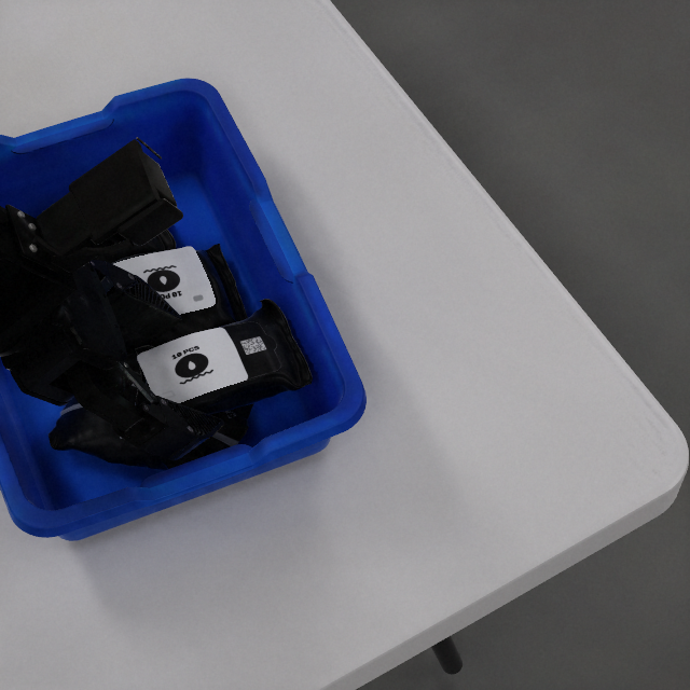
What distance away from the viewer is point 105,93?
119.1cm

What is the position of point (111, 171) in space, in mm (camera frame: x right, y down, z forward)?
(-128, -95, 806)

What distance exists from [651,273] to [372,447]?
1104 mm

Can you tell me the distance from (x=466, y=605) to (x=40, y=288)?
0.346 metres

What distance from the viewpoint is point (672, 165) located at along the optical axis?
6.988 feet

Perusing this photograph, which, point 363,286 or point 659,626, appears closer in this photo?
point 363,286

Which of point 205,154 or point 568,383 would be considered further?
point 205,154

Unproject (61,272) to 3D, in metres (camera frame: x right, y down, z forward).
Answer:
(-0.156, -0.040, 0.812)

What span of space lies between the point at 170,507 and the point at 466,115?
130.5 centimetres

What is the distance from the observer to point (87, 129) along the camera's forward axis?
1079 mm

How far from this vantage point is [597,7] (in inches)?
90.51

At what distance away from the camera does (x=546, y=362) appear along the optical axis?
1051 mm

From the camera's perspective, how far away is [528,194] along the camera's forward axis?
2.102m

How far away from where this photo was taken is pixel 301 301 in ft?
3.270

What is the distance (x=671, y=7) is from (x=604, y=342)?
1.384m

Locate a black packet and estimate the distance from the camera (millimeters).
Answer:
(242, 372), 976 millimeters

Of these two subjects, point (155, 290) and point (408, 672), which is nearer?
point (155, 290)

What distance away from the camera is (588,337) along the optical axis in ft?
3.484
